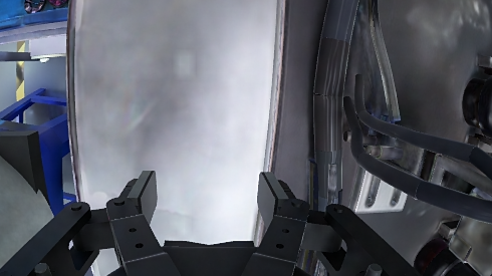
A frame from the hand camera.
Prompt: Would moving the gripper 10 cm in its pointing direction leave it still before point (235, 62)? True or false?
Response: False.

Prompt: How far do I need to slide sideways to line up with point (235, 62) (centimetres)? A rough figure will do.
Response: My estimate is 2 cm to the right.

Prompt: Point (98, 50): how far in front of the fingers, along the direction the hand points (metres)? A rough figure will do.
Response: 0.05 m along the approach axis.

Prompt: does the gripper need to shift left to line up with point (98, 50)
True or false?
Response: True.

